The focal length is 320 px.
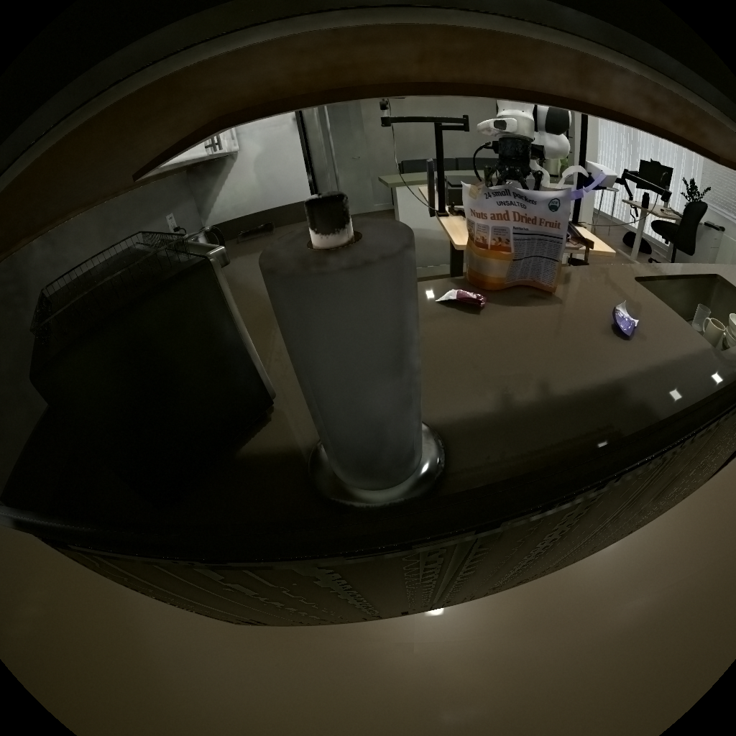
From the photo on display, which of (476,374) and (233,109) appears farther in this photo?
(476,374)

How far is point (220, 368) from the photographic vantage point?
1.329 ft

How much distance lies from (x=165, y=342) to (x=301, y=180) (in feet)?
4.482

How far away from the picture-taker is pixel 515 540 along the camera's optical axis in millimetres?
422

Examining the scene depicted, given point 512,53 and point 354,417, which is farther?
point 354,417

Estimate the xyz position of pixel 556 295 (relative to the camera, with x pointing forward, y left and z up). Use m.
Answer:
(0.705, -0.475, 0.182)

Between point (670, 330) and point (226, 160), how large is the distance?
1.842 metres

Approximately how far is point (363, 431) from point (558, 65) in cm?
36.0

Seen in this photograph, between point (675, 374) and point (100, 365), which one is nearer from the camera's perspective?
point (100, 365)

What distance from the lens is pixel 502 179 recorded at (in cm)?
60.0

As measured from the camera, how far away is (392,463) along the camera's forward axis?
13.64 inches

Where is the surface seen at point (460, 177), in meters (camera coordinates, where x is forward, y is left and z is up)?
(1.590, -0.533, 1.101)

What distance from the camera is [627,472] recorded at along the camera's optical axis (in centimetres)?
34.3

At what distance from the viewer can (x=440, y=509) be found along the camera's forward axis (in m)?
0.255

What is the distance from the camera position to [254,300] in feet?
2.869

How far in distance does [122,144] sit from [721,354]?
3.791ft

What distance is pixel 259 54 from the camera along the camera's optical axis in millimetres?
107
